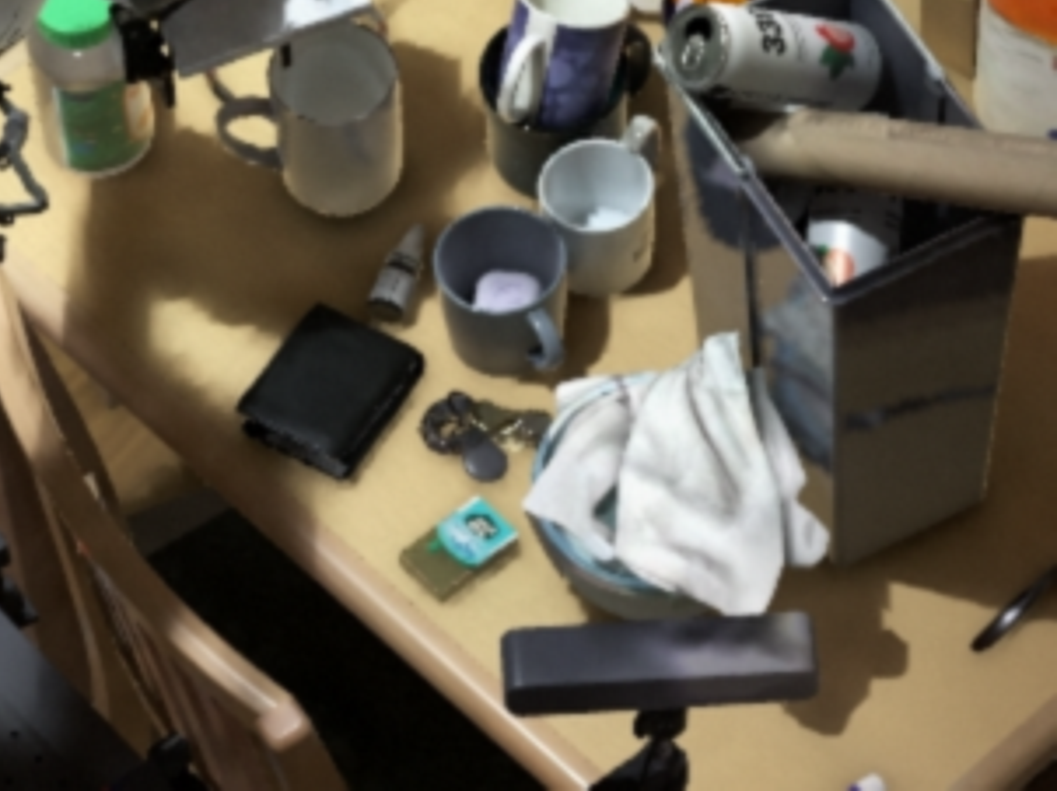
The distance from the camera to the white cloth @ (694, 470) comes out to 3.9 m.
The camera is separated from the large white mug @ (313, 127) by 4.0 m.
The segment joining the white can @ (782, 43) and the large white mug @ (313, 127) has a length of 0.4 m.
